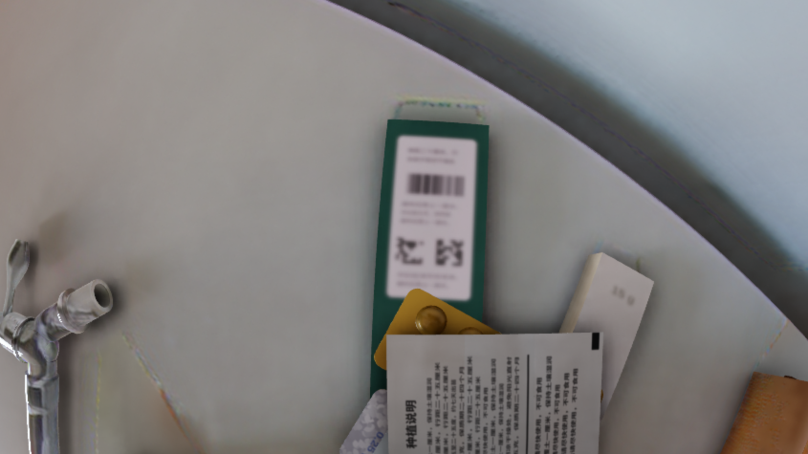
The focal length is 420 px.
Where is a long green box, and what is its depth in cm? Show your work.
Position in the image: (443, 257)
Endpoints: (375, 258), (484, 263)
Size in pixels = √((484 - 375)² + (263 - 258)²) = 109 px
True size ≈ 4.8 cm
Distance from the camera = focal length · true size / size in pixels = 420 · 4.8 / 109 = 18.5 cm
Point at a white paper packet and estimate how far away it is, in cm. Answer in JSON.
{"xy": [543, 436], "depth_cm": 17.8}
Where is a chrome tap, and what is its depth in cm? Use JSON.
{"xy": [24, 345], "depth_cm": 14.8}
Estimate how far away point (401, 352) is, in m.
0.17
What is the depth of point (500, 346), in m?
0.18
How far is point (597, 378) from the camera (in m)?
0.18
